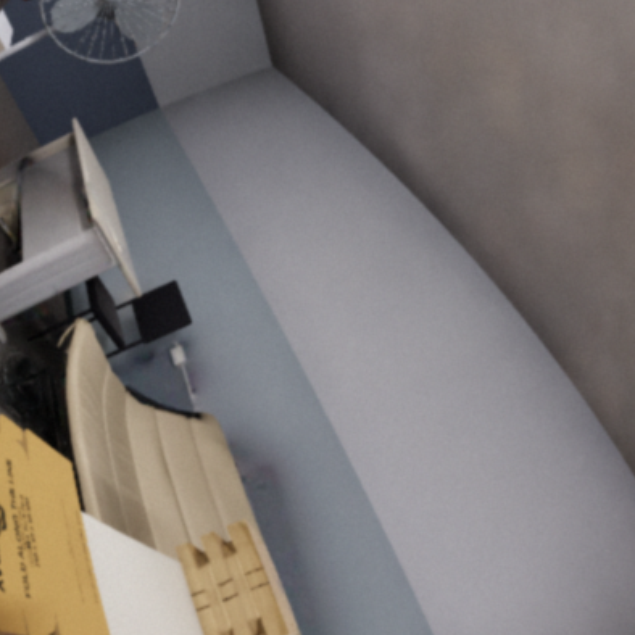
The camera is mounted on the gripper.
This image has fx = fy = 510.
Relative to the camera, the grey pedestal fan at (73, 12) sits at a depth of 50.3 inches.
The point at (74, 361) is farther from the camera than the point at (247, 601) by 34.0 inches.
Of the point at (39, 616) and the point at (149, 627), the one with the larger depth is the point at (149, 627).
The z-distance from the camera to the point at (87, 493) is 55.6 inches.
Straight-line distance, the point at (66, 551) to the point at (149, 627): 10.7 inches.
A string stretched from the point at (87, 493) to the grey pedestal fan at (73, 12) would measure 60.8 inches.
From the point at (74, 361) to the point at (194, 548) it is 41.2 inches.
